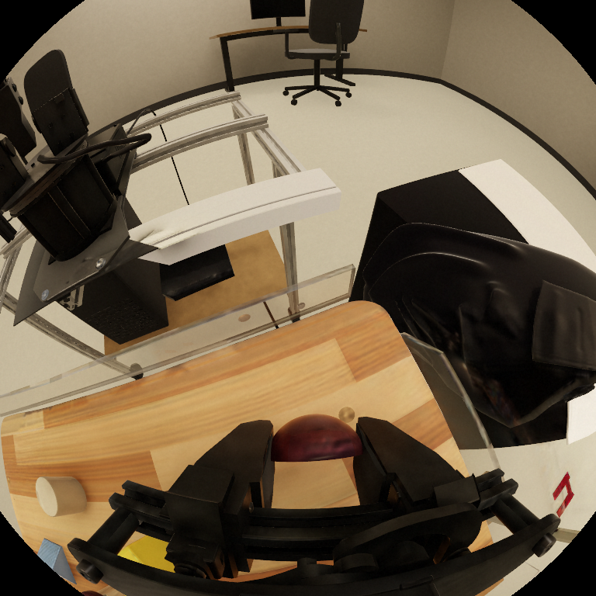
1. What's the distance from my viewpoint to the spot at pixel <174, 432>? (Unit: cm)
12.2 cm.
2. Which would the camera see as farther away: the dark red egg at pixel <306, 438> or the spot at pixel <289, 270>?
The spot at pixel <289, 270>.
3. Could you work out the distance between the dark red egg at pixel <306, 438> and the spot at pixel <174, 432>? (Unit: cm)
10.7 cm.
